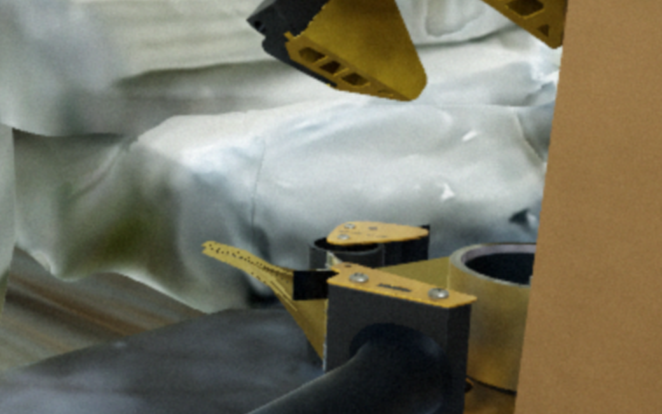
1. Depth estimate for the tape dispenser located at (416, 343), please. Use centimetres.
31.6 cm
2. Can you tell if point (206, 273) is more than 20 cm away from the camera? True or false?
True
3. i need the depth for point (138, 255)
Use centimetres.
53.1 cm
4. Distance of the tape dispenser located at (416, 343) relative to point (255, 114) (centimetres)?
28.7 cm
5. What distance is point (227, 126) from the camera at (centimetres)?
53.2 cm
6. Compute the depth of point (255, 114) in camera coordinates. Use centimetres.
56.5 cm
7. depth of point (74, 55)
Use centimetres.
48.4 cm
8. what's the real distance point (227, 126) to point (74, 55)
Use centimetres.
10.3 cm
